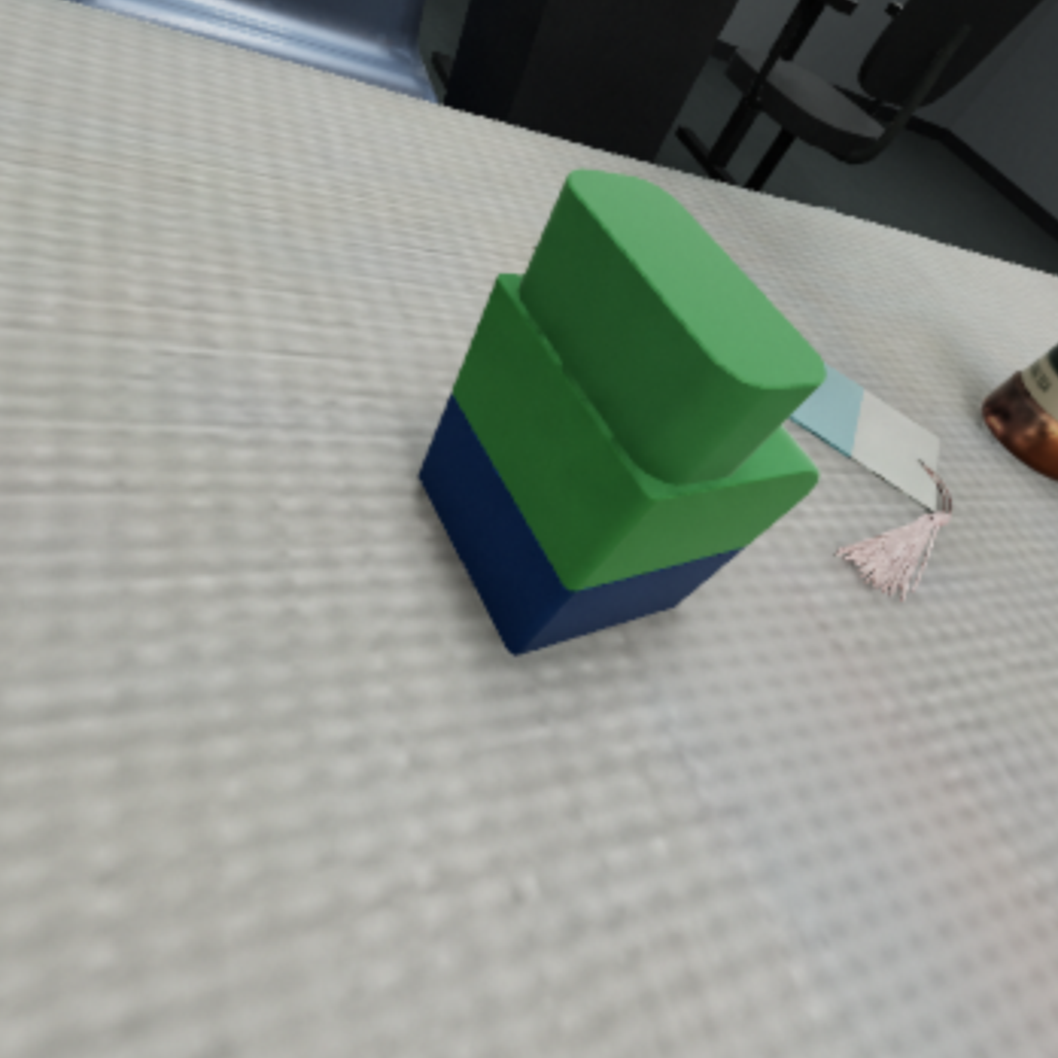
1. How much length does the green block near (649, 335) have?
3.3 inches
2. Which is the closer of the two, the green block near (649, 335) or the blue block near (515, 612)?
the green block
